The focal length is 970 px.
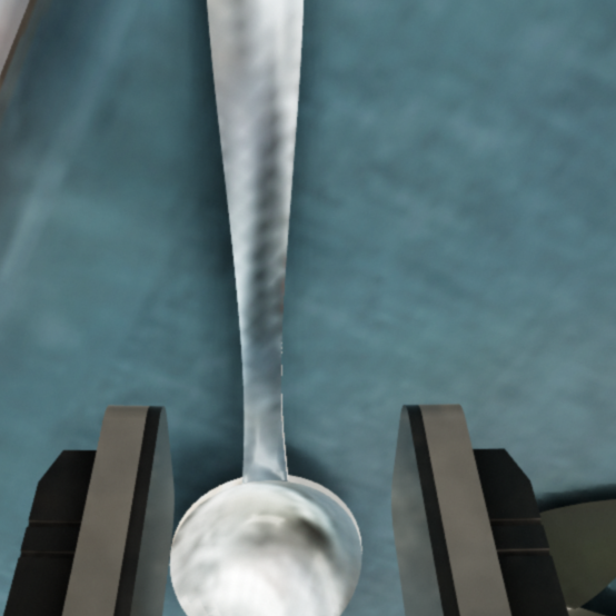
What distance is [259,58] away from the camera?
0.428 ft

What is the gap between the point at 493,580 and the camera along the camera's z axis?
0.319ft

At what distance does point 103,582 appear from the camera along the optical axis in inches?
3.76

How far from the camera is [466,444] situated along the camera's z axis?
0.365 ft

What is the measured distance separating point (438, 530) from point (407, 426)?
0.02m

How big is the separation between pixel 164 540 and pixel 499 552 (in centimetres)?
4.1

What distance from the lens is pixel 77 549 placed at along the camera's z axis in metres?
0.10

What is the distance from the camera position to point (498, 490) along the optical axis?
0.11 metres

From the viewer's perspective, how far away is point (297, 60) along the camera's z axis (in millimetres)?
132

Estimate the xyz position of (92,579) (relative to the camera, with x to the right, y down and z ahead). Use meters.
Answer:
(-0.022, 0.027, 0.096)

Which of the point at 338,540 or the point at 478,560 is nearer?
the point at 478,560

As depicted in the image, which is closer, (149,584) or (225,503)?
(149,584)

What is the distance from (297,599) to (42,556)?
4.51 inches

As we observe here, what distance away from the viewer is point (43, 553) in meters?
0.10

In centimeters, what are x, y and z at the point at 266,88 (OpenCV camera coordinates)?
(-0.6, -3.0, 13.3)

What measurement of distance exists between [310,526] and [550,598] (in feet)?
0.34

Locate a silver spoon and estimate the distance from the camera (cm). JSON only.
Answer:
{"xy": [268, 549], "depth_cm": 20.5}
